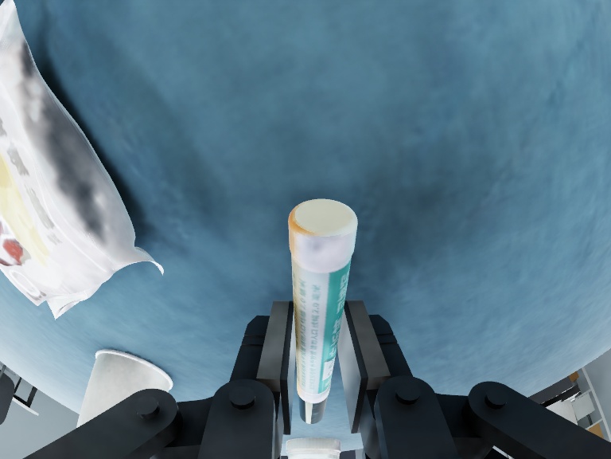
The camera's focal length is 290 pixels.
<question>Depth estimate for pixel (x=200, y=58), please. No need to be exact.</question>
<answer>6 cm.</answer>
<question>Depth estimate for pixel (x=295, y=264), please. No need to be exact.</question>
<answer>7 cm.</answer>
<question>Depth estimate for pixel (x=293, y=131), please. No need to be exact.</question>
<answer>8 cm.</answer>
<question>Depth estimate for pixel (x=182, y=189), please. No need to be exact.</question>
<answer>9 cm.</answer>
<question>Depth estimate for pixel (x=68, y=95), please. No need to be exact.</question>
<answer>6 cm.</answer>
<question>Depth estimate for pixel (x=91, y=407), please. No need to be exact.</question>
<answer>12 cm.</answer>
